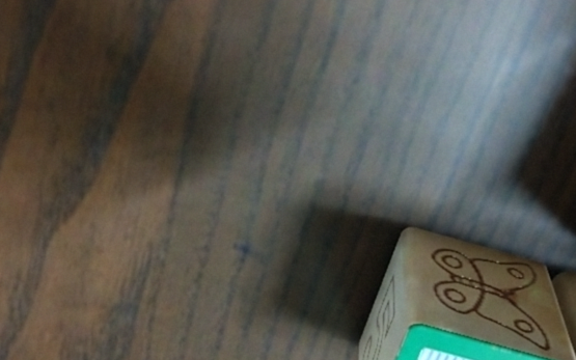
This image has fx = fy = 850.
What depth does the camera see pixel (307, 286) at? Reply in plain English.

Pixel (307, 286) sits about 165 millimeters away.

In this picture, how far from the camera is pixel (66, 242)? Reply in plain English.

Maybe 166 millimeters.

Pixel (360, 350) is it farther from camera than pixel (477, 80)? Write 1 for yes and 0 for no.

1

What distance separates pixel (477, 80) from pixel (258, 260)? Reply in plain English.

Approximately 54 millimeters.

Estimate the distance that separates pixel (266, 186) and pixel (307, 286). Reply in plain English.

23 millimeters

At what distance from the camera does pixel (278, 286) appear? Reply in plain English.

It's 166 millimeters away.

Give me the depth of pixel (266, 186). Reply in plain English.

Roughly 156 millimeters from the viewpoint.

What's the depth of pixel (258, 260) in this frame? Reply in plain English.

Roughly 163 millimeters.

